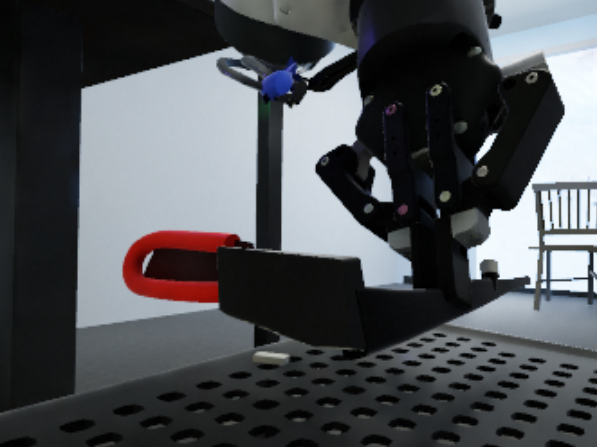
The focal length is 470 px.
does the surface at column 426, row 244 sit closer to the lens than the clamp seen at column 316, row 310 does
Return a boolean.
false
For the surface at column 152, row 364 and the surface at column 354, row 18, which is farther from the camera? Reply in plain English.
Of the surface at column 152, row 364 and the surface at column 354, row 18, the more remote from the camera is the surface at column 152, row 364.
Which is the more distant of the surface at column 22, row 375 and the surface at column 504, row 422? Reply in plain English.
Looking at the surface at column 22, row 375 and the surface at column 504, row 422, the one further back is the surface at column 22, row 375.
Is it more than 0.98 m from the camera to the surface at column 24, row 96? Return a boolean.
false
Find the distance between the clamp seen at column 316, row 310 and the surface at column 22, row 375. Reply in plain English.
Measured point to point, the clamp seen at column 316, row 310 and the surface at column 22, row 375 are 0.502 m apart.
For the log: distance between the surface at column 504, row 422 and the surface at column 354, row 18? Reply in plain English.
The vector from the surface at column 504, row 422 to the surface at column 354, row 18 has a length of 0.243 m.
